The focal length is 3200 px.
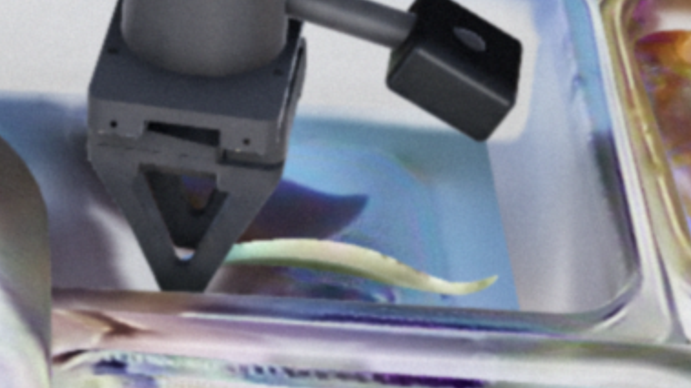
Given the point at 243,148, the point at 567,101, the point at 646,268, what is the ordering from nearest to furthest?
the point at 243,148
the point at 646,268
the point at 567,101

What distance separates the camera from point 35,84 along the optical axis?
1.311 metres

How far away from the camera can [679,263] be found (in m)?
1.172

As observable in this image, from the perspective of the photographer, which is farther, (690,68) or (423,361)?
(690,68)

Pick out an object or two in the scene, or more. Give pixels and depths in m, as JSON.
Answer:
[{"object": "thin curved strip", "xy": [276, 252], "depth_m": 1.220}]

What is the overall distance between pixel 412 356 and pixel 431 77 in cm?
9.6

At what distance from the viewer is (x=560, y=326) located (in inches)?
44.21

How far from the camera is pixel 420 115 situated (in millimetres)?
1328

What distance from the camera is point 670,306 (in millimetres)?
1141

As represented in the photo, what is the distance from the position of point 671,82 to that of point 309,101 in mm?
150

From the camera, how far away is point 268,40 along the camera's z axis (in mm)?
1084

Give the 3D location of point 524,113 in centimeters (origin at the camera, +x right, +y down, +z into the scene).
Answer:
(7.4, -3.3, 131.9)

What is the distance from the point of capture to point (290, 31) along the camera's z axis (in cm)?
110.8

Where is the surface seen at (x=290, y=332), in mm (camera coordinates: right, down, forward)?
(-19, 47, 1095)

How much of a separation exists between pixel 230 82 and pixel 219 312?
0.083 m

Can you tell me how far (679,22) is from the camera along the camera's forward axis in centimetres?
134.5

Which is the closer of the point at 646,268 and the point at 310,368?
the point at 310,368

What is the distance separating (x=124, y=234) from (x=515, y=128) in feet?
0.600
